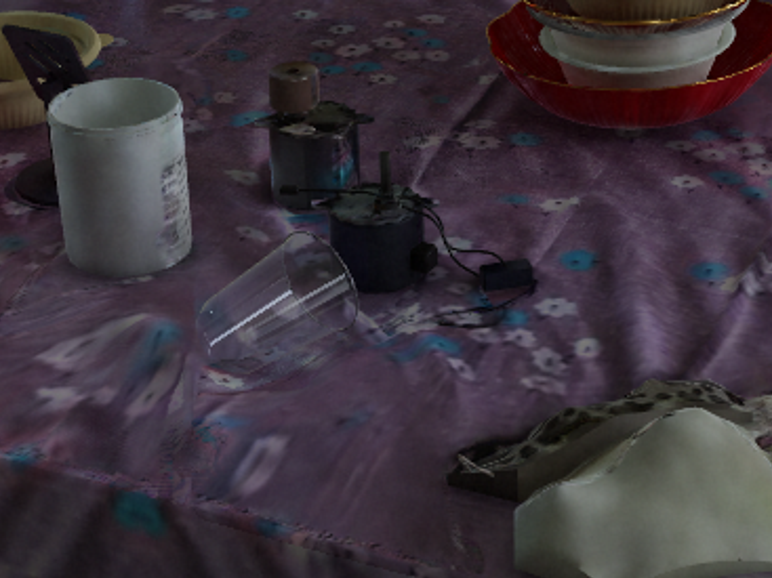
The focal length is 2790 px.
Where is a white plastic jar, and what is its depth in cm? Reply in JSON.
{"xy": [106, 156], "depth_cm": 177.6}
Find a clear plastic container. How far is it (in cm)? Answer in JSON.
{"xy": [306, 267], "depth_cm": 168.5}
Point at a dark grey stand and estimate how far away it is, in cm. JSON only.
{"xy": [53, 80], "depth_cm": 191.2}
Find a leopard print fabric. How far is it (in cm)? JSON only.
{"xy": [562, 446], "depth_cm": 153.3}
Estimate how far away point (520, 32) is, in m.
2.043
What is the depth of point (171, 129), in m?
1.787
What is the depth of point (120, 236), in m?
1.805
